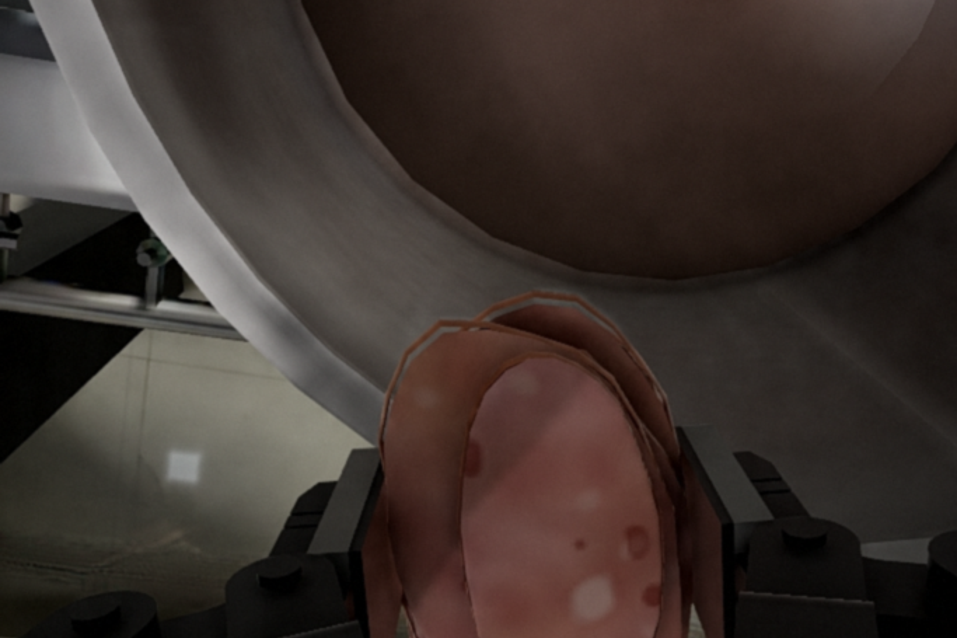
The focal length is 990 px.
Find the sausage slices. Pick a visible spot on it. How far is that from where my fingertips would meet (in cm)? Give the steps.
Where the fingertips would meet: at (537, 506), depth ≈ 15.2 cm
Sausage slices: at (521, 562), depth ≈ 13.3 cm
Ahead = object depth − fingertip depth = 13.3 − 15.2 = -1.9 cm
Right of the fingertips ≈ -0.2 cm
Down from the fingertips ≈ 0.3 cm
Total distance = √(ahead² + right² + down²) = √((-1.9)² + (-0.2)² + 0.3²) = 1.9 cm
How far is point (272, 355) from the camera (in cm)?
21.1
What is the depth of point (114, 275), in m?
1.085
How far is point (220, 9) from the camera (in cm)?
29.3
